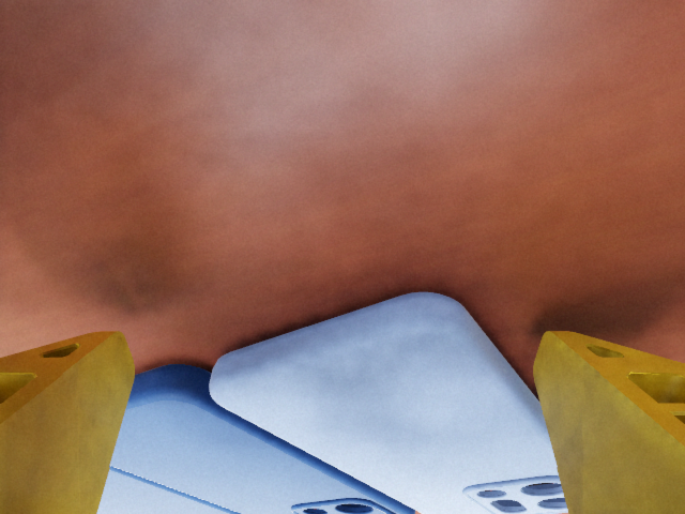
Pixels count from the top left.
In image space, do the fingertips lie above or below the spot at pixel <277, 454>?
above
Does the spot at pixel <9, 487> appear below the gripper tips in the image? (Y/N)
Y
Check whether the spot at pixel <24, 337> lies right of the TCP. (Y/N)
N
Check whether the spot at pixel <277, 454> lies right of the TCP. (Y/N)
N
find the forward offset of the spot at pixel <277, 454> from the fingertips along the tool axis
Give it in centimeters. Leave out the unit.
1.5
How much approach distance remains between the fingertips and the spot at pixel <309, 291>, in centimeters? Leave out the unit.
0.6
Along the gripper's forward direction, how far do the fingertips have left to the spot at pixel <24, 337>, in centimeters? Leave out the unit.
1.6
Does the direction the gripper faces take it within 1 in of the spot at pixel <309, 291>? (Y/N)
Y
